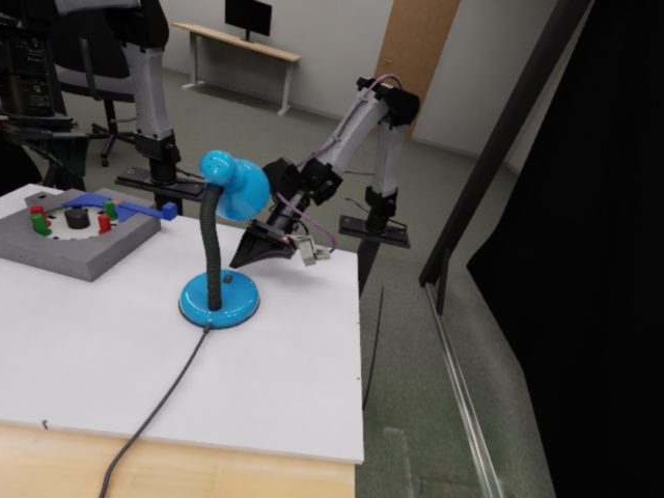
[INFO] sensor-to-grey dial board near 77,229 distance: 24.6 inches
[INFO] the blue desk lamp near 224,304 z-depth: 22.3 inches
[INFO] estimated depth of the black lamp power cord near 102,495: 14.0 inches
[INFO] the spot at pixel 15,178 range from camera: 62.4 inches
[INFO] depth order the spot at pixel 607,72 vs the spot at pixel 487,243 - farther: The spot at pixel 487,243
